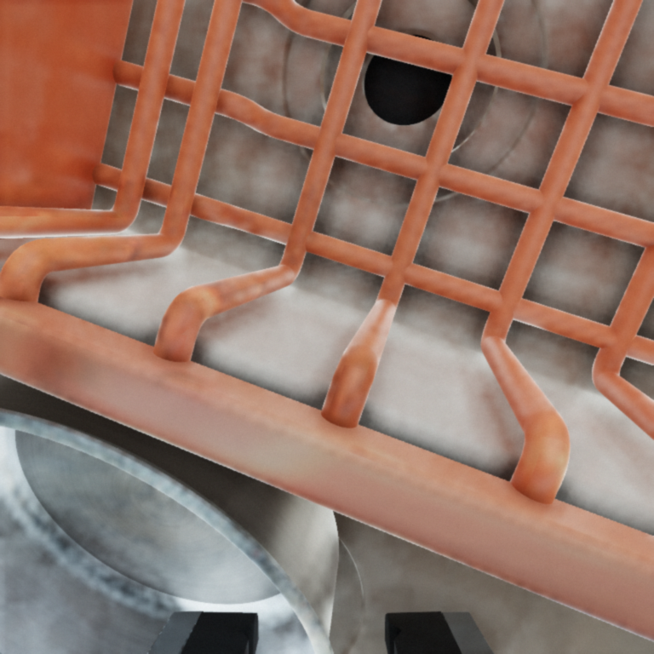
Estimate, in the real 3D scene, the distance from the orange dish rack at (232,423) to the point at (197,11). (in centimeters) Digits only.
10.3

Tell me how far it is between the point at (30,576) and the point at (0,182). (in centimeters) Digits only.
10.6

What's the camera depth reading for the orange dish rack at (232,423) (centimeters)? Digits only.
4.2

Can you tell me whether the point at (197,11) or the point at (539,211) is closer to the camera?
point at (539,211)

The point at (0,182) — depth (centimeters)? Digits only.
6.4

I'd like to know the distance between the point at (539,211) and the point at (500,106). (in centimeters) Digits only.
3.3

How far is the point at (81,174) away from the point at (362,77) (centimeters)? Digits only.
6.3

